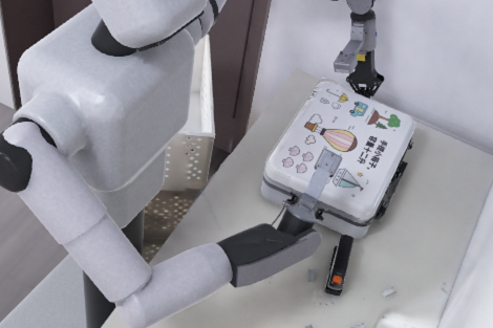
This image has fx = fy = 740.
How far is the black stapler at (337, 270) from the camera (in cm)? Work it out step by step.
True span ≈ 13.1 cm
Endpoints: (332, 294), (346, 234)
Span in pixels = sqrt((346 - 332)^2 + (294 - 234)^2) = 62 px
Depth = focal length * true span / span in pixels = 740 * 13.1 / 62 = 156.4 cm
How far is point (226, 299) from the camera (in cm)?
152.5
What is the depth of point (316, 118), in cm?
173.5
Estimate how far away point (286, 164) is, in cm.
163.0
